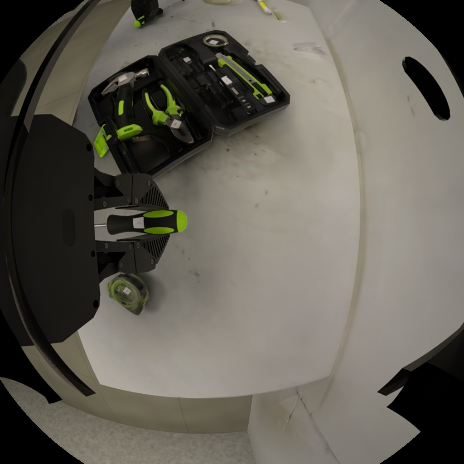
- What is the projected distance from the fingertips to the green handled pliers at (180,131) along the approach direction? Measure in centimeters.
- 6.0 cm
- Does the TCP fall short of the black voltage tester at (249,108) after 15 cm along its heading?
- no
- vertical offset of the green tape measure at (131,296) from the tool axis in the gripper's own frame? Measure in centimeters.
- 11.3 cm down
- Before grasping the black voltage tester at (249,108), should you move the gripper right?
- yes
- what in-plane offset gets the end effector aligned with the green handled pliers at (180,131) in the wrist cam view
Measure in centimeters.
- 0.2 cm to the right, 13.8 cm up
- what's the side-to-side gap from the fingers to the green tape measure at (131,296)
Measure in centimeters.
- 7.4 cm to the left
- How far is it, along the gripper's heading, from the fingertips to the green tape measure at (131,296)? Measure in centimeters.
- 4.2 cm
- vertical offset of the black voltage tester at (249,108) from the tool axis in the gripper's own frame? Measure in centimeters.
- 18.3 cm up
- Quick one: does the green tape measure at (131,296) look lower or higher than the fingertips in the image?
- lower
